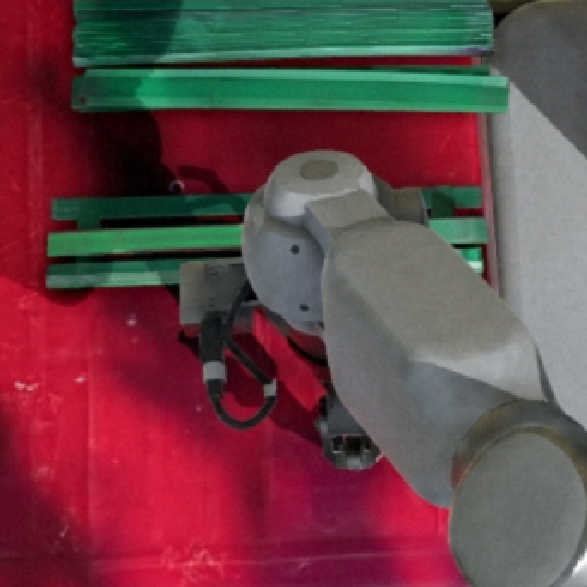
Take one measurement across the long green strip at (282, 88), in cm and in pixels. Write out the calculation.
Actual size: about 30.4 cm
Edge pixels: (80, 86), (509, 92)
Apparent size = sqrt((509 - 80)^2 + (92 - 86)^2) = 429 px
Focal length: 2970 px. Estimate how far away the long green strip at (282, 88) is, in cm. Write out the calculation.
Depth = focal length * actual size / apparent size = 2970 * 30.4 / 429 = 210.5 cm
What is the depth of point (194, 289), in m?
1.76
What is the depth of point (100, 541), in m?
1.98
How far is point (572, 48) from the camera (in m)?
2.37
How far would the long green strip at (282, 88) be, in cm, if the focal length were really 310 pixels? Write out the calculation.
Depth = focal length * actual size / apparent size = 310 * 30.4 / 429 = 22.0 cm
